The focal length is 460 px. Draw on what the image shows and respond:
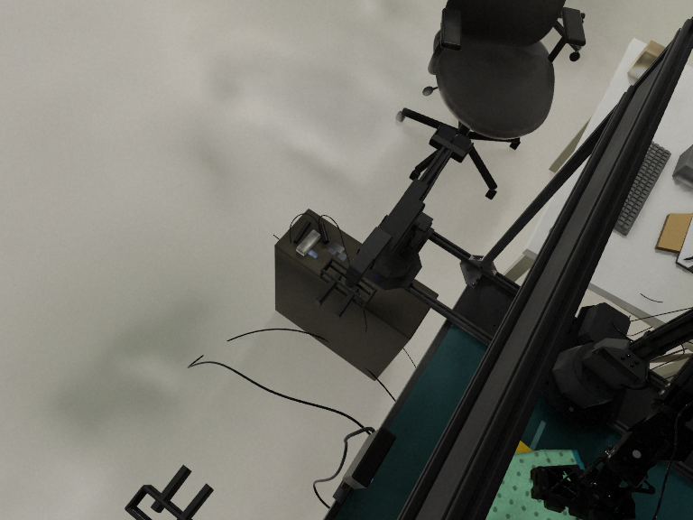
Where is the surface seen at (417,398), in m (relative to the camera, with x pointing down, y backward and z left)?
(0.312, -1.026, -0.160)

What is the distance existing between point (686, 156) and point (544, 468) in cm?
126.8

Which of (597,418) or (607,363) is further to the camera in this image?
(597,418)

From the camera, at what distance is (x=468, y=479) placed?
11.40 inches

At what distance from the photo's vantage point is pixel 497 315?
1.15m

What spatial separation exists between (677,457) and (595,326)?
1.574 ft

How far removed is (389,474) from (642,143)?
773 mm

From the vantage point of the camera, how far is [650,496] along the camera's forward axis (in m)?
1.00

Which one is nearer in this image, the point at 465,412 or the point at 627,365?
the point at 465,412

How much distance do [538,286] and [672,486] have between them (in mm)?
890

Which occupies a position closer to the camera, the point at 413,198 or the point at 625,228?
the point at 413,198

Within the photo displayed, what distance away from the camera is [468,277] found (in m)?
1.19

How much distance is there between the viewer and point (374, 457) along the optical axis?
2.451 feet

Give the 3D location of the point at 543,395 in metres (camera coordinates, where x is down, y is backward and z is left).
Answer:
(0.307, -1.030, -0.446)

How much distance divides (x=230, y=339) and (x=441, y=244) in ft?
3.16

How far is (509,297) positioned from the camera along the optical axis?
3.871 ft

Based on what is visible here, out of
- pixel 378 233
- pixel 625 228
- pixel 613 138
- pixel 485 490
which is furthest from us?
pixel 625 228

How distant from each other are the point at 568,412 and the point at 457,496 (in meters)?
0.86

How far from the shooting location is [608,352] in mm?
947

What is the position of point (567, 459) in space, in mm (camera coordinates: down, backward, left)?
(402, -915, -443)

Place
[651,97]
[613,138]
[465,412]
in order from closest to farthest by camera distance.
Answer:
[465,412] < [651,97] < [613,138]

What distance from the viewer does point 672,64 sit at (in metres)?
0.53

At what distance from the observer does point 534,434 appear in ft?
3.36
